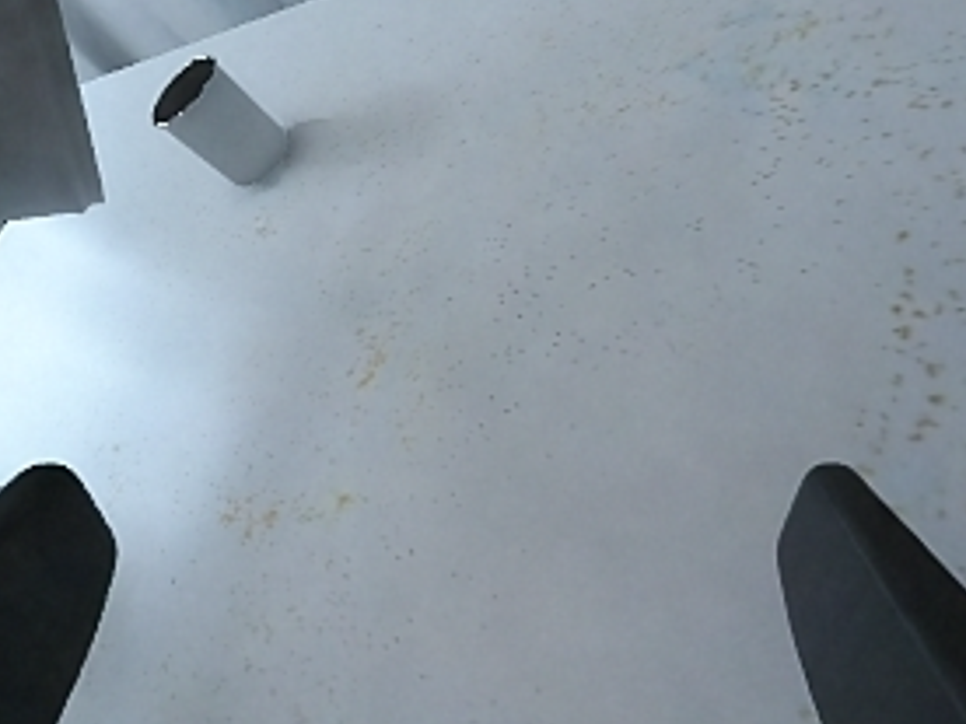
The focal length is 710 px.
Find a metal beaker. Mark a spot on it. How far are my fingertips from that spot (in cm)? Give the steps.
Where the fingertips would meet: pixel (444, 511), depth ≈ 10.0 cm
Metal beaker: pixel (222, 117), depth ≈ 54.0 cm
Forward = object depth − fingertip depth = 54.0 − 10.0 = 44.0 cm
Right of the fingertips ≈ -20.5 cm
Down from the fingertips ≈ -21.6 cm
Total distance = √(forward² + right² + down²) = √(44.0² + (-20.5)² + (-21.6)²) = 53.1 cm
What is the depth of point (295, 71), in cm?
64.9
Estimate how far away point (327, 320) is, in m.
0.457
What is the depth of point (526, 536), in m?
0.312
